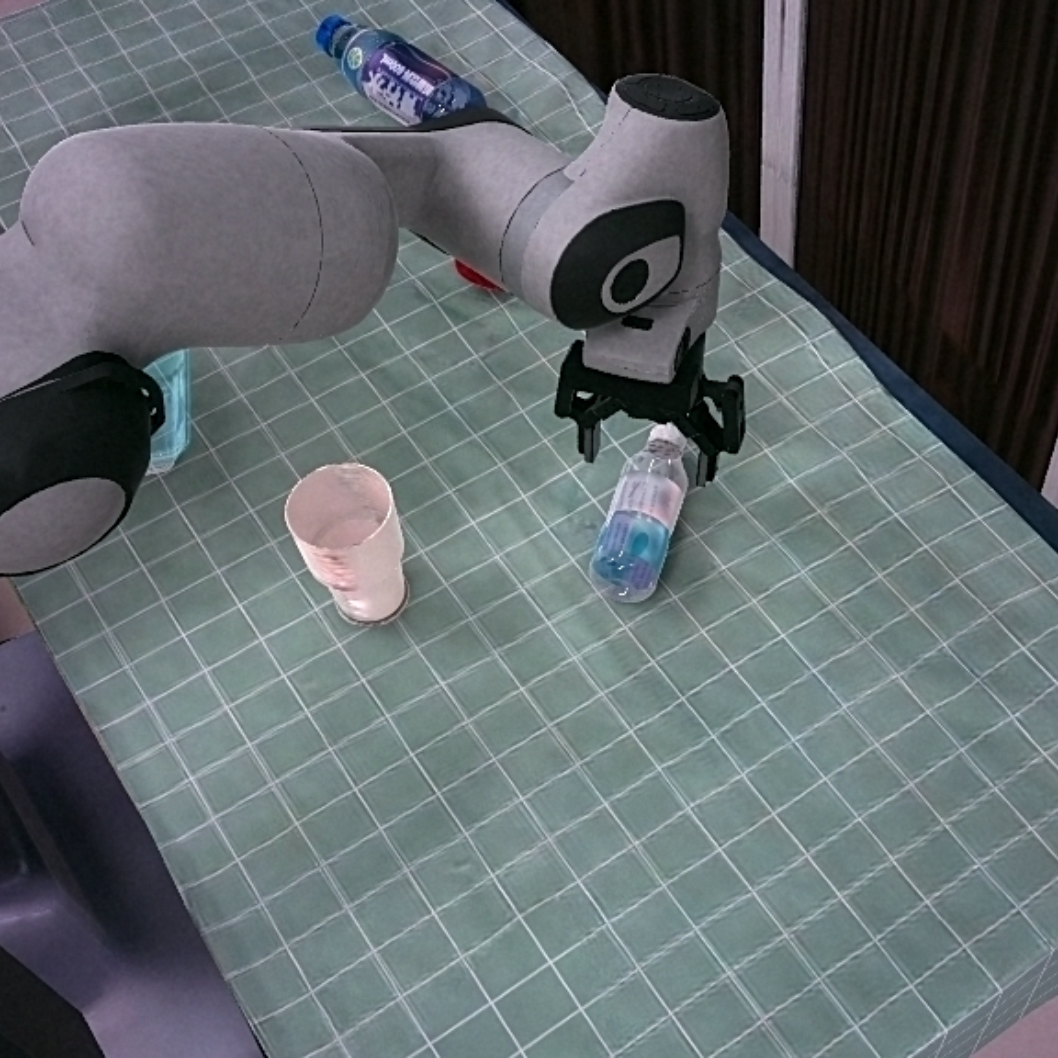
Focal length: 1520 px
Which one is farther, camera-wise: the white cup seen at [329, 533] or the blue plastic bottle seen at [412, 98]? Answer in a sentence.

The blue plastic bottle is further.

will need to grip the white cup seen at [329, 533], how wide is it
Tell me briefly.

roughly 0.07 m

